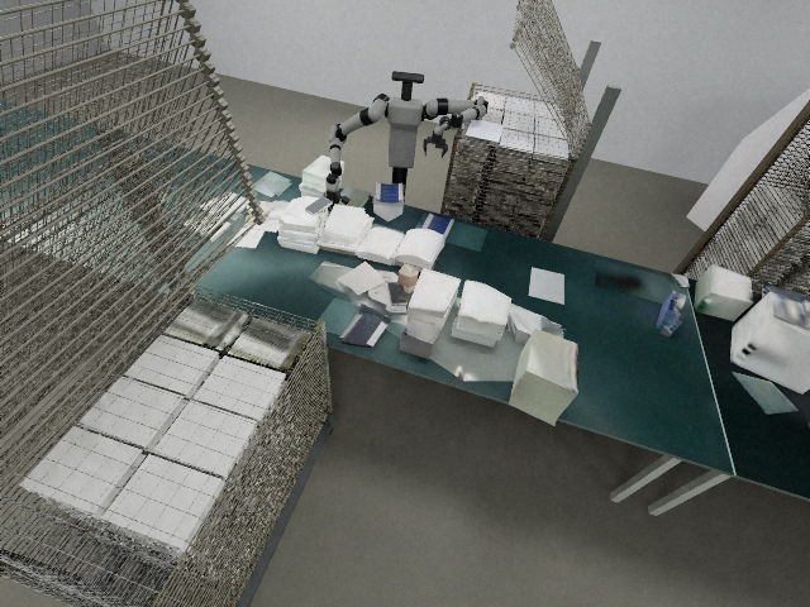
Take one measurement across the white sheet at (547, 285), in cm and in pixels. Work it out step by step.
Actual span: about 18.3 cm
Edge pixels: (530, 281), (564, 289)
Span in the image = sqrt((564 - 530)^2 + (289 - 281)^2) = 35 px
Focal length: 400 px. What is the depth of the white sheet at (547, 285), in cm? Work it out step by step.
Depth = focal length * actual span / span in the image = 400 * 18.3 / 35 = 209.1 cm
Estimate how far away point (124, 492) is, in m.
1.124
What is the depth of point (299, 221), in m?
2.094
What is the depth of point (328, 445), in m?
2.225
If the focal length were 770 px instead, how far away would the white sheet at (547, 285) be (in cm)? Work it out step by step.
Depth = focal length * actual span / span in the image = 770 * 18.3 / 35 = 402.6 cm
